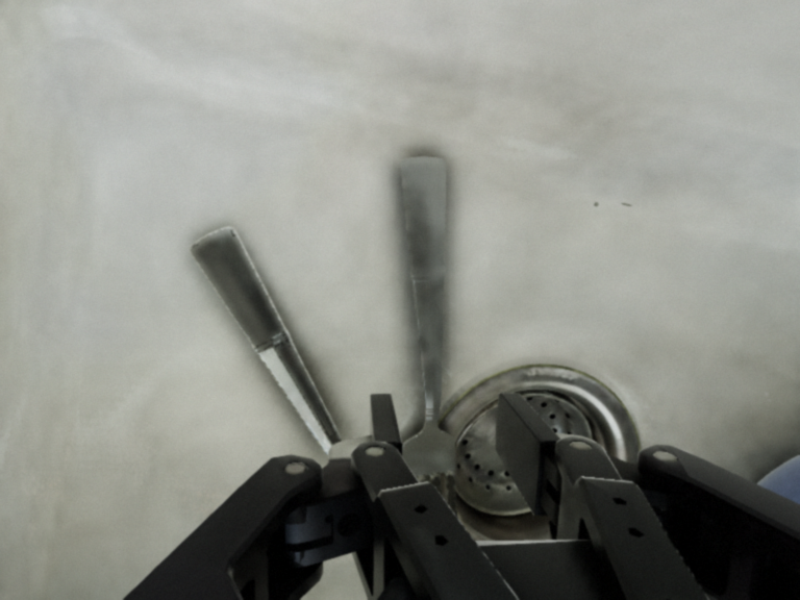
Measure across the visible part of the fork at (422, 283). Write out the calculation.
Actual size: about 14.9 cm
Opposite edges: (419, 157), (429, 474)
Size in pixels = sqrt((429 - 419)^2 + (474 - 157)^2) = 317 px
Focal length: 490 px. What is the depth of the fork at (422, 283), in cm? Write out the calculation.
Distance = focal length * actual size / size in pixels = 490 * 14.9 / 317 = 23.0 cm
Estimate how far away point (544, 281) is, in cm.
23.3
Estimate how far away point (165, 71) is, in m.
0.194
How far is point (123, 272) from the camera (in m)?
0.206
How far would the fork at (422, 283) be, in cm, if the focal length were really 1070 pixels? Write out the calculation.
Distance = focal length * actual size / size in pixels = 1070 * 14.9 / 317 = 50.3 cm
